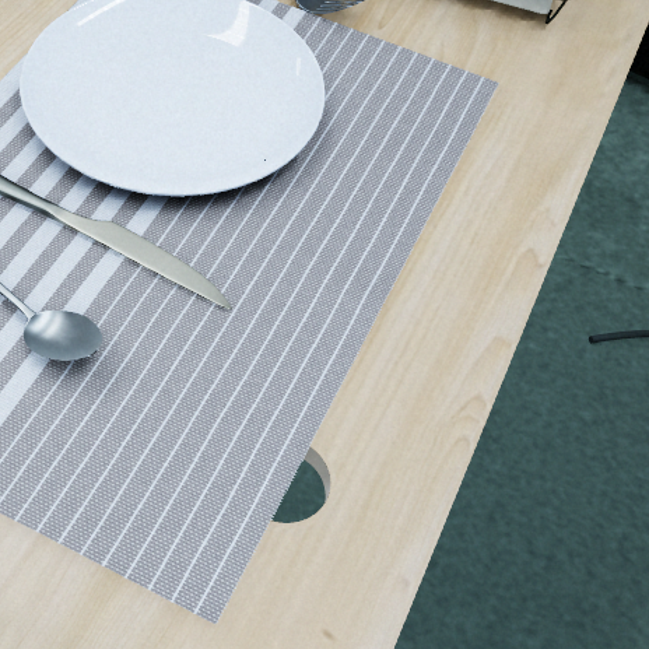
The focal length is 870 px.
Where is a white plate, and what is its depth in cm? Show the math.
Pixel: (183, 108)
Opposite edges: (19, 90), (324, 90)
Size in pixels = 324 - 19 = 305 px
Physical size ≈ 20.2 cm
Distance from the camera = focal length · physical size / size in pixels = 870 · 20.2 / 305 = 57.6 cm
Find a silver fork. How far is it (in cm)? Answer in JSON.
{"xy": [318, 6], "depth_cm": 65.4}
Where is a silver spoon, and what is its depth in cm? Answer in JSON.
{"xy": [72, 346], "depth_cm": 48.8}
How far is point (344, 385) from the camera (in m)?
0.496
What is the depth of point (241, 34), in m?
0.625
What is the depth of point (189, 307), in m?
0.515
